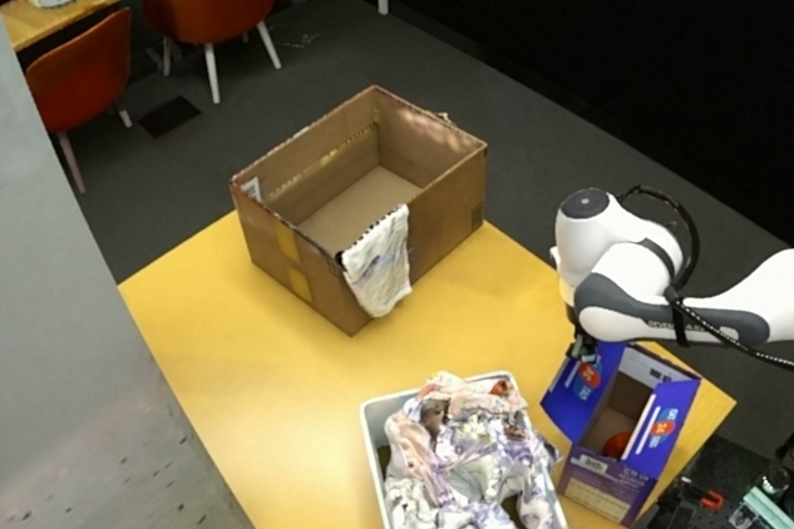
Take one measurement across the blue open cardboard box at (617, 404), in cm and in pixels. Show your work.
Actual span ~ 32.3 cm
Opposite edges: (570, 499), (645, 348)
Span in pixels = sqrt((645 - 570)**2 + (499 - 348)**2) = 169 px
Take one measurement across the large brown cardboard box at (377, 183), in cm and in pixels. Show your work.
Actual span ~ 55.6 cm
Opposite edges: (269, 277), (450, 121)
Span in pixels = sqrt((450 - 269)**2 + (277 - 121)**2) = 239 px
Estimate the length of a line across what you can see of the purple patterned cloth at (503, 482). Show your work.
Actual span ~ 22.4 cm
Opposite edges: (429, 452), (547, 501)
Span in pixels = sqrt((547 - 429)**2 + (501 - 452)**2) = 128 px
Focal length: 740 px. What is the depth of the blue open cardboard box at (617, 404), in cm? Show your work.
Distance = focal length * actual span / span in pixels = 740 * 32.3 / 169 = 141.4 cm
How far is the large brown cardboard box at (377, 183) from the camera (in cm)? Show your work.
Distance = focal length * actual span / span in pixels = 740 * 55.6 / 239 = 172.2 cm
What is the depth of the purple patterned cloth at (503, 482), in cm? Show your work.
Distance = focal length * actual span / span in pixels = 740 * 22.4 / 128 = 129.5 cm
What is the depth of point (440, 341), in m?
1.61
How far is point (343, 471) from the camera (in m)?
1.40
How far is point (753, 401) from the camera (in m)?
2.40
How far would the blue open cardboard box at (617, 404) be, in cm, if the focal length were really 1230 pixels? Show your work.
Distance = focal length * actual span / span in pixels = 1230 * 32.3 / 169 = 235.1 cm
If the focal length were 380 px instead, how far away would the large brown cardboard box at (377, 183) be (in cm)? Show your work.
Distance = focal length * actual span / span in pixels = 380 * 55.6 / 239 = 88.4 cm
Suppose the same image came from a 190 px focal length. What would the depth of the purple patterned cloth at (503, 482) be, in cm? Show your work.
Distance = focal length * actual span / span in pixels = 190 * 22.4 / 128 = 33.2 cm
